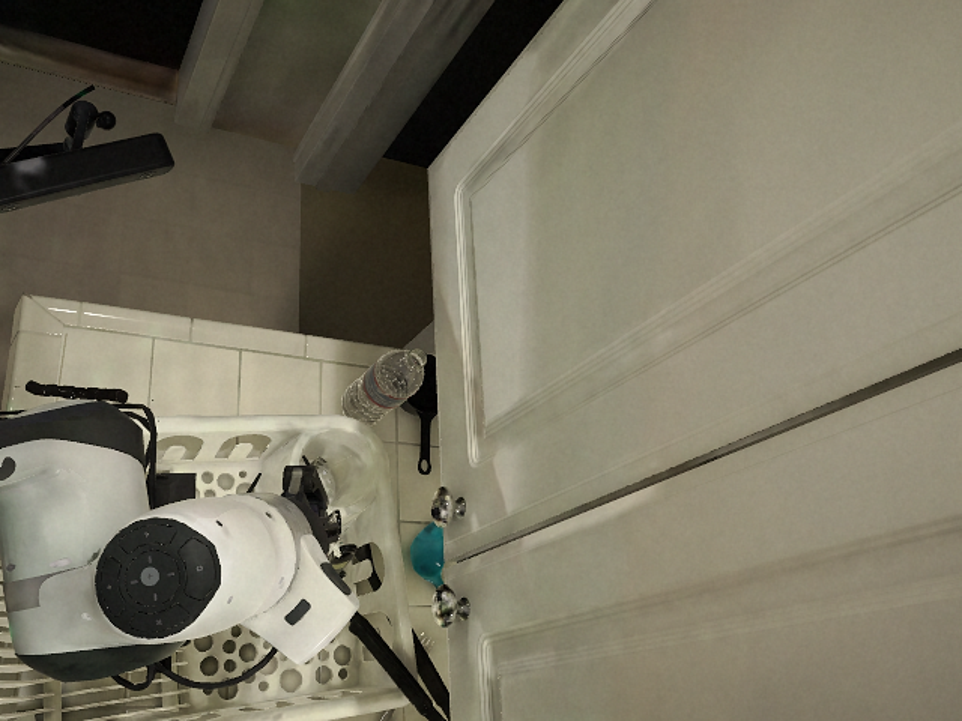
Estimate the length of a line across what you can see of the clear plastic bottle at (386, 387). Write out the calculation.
Real size: about 6.1 cm
Edge pixels: (369, 368), (402, 403)
Size in the image = sqrt((402 - 369)^2 + (403 - 368)^2) = 48 px
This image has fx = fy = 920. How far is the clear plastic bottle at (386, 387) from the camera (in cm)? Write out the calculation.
Depth = focal length * real size / size in the image = 920 * 6.1 / 48 = 116.9 cm
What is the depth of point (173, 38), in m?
2.437
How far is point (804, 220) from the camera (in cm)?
44.3
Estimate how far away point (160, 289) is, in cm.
216.7
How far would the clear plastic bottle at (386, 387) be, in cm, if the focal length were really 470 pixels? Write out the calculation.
Depth = focal length * real size / size in the image = 470 * 6.1 / 48 = 59.7 cm
